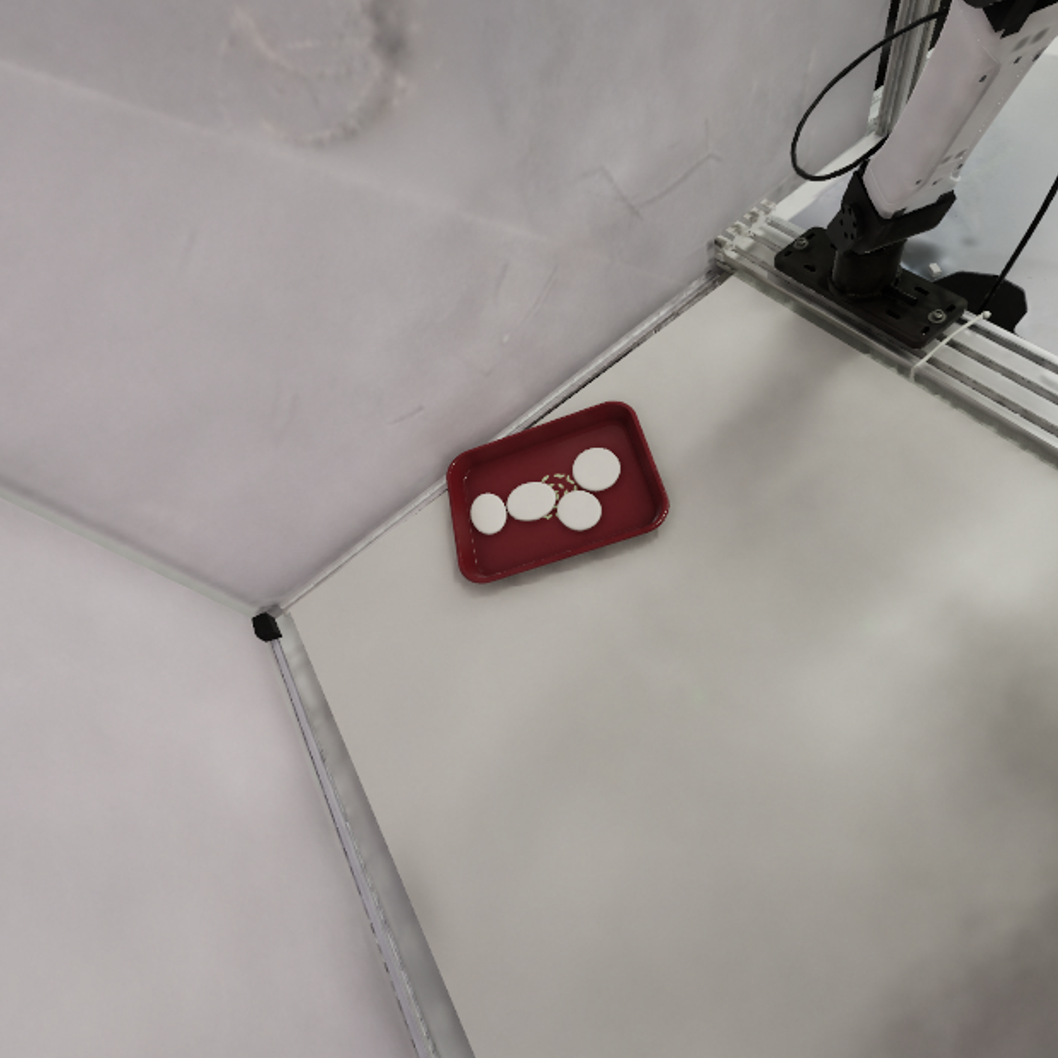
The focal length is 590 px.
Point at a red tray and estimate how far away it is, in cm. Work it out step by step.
Position in the image: (558, 445)
Edge pixels: (453, 524), (652, 458)
Apparent size = √((652 − 453)² + (524 − 458)²) = 210 px
Physical size ≈ 23.8 cm
Depth = focal length × physical size ÷ apparent size = 590 × 23.8 ÷ 210 = 66.9 cm
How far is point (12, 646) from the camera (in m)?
0.399
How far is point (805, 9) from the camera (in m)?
0.619
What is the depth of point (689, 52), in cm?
57.4
